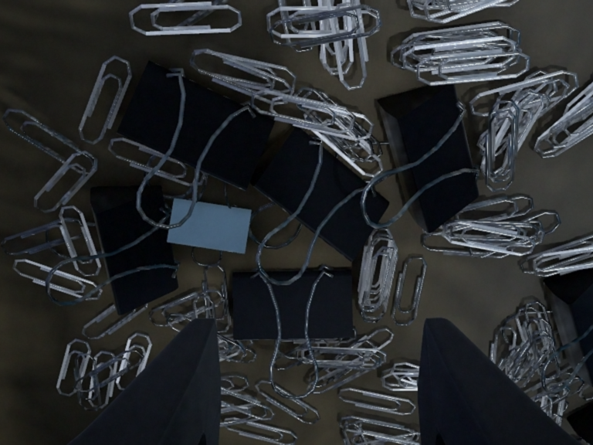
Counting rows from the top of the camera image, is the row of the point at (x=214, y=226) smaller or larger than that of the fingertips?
Smaller
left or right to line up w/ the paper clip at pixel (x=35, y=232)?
Left
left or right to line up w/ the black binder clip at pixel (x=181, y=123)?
Left
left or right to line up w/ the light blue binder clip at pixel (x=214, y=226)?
Left
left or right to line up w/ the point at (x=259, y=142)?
Left
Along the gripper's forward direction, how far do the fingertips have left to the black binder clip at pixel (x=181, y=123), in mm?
83mm
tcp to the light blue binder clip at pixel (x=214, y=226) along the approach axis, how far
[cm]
9cm
